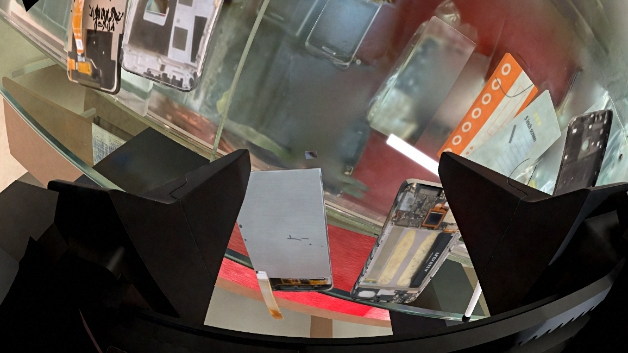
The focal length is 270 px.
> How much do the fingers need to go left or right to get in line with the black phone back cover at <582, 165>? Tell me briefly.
Looks like 23.0 centimetres right.
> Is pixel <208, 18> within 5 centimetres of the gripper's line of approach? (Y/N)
N
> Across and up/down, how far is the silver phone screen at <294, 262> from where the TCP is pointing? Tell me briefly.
Just 3.8 centimetres left and 12.0 centimetres down.
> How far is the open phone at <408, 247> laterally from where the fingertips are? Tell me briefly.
Best guess: 5.5 centimetres right.
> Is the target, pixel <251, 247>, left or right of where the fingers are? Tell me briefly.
That's left.
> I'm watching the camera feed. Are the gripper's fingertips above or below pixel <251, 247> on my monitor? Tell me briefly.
In the photo, the gripper's fingertips are above pixel <251, 247>.
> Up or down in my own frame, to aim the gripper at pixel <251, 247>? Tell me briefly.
Move down.
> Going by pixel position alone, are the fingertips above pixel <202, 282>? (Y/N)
Y.
